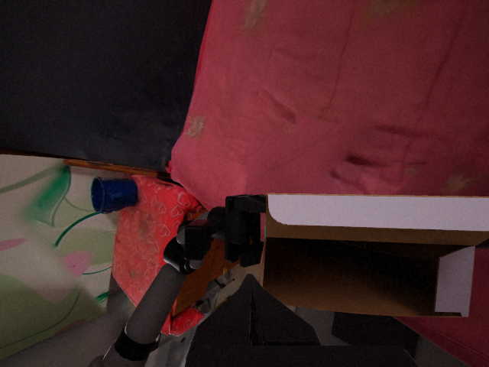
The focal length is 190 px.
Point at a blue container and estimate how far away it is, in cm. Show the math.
Location: (103, 191)
Opposite edges: (113, 212), (115, 178)
Apparent size = √((115 - 113)² + (212 - 178)²) = 34 px
True size ≈ 9.3 cm
Depth = focal length · true size / apparent size = 190 · 9.3 / 34 = 52.0 cm
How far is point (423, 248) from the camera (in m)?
0.185
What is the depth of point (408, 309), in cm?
15.3
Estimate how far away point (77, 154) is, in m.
0.490
